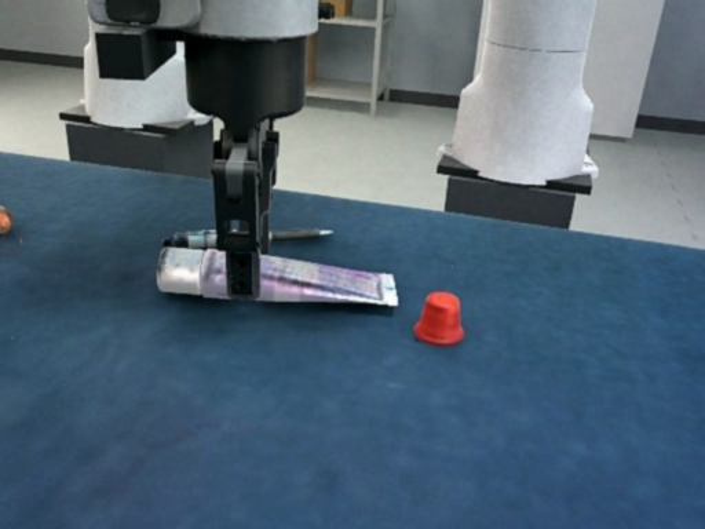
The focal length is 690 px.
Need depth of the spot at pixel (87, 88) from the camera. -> 90.1 cm
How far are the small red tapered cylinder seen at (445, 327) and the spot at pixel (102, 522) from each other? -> 23.7 cm
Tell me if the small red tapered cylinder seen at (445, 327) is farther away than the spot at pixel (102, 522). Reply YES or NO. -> YES
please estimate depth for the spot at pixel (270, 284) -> 47.9 cm
